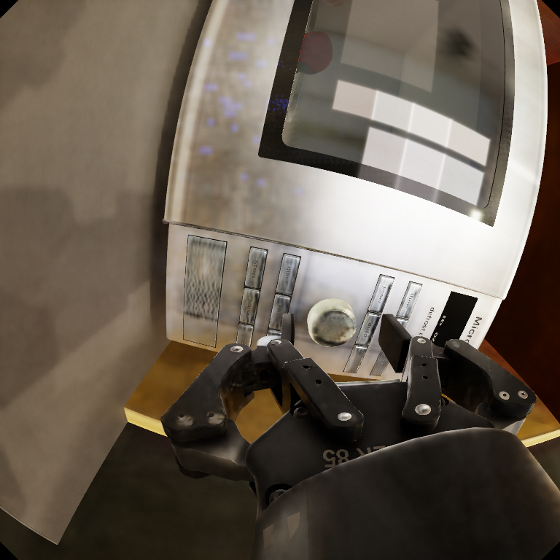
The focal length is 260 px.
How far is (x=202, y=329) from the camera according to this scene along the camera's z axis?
0.184 meters

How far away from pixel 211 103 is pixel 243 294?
0.404 feet

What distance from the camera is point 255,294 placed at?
17.0cm

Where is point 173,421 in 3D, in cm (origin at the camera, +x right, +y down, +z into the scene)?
(-3.3, 4.4, 6.9)

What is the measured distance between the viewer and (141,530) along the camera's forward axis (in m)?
0.096

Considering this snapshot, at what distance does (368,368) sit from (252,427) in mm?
99

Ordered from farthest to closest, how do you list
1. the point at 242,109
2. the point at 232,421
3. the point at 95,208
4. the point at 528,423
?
the point at 528,423 → the point at 242,109 → the point at 95,208 → the point at 232,421

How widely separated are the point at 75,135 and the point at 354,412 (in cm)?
14.5

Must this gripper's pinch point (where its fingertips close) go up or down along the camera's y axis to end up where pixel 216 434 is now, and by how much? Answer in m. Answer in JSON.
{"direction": "down", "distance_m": 0.017}

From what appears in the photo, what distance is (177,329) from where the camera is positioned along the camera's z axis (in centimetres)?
18.7

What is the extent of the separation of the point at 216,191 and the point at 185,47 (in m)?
0.113

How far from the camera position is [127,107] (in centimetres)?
10.0

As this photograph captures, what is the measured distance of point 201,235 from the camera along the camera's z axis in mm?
160

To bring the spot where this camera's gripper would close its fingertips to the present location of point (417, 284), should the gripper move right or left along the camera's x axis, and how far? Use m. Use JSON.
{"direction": "right", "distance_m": 0.055}

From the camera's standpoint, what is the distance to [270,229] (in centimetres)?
15.5

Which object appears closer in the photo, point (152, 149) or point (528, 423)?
point (152, 149)

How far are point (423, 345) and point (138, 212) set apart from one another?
177mm

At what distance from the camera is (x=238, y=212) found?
152 millimetres

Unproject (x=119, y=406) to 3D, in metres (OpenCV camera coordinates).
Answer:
(-0.117, 0.092, 0.153)

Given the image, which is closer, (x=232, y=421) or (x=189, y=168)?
(x=232, y=421)

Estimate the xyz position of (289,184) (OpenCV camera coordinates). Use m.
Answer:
(0.006, -0.054, 0.144)

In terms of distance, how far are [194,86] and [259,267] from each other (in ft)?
0.405

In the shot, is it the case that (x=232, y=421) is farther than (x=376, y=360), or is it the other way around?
(x=376, y=360)

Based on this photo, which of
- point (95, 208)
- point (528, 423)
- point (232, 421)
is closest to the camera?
point (232, 421)

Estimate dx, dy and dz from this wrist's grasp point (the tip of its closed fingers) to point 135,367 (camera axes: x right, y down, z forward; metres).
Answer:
(-0.150, 0.037, 0.007)

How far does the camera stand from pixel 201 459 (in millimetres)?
67

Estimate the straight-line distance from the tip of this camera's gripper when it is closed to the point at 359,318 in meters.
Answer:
0.018
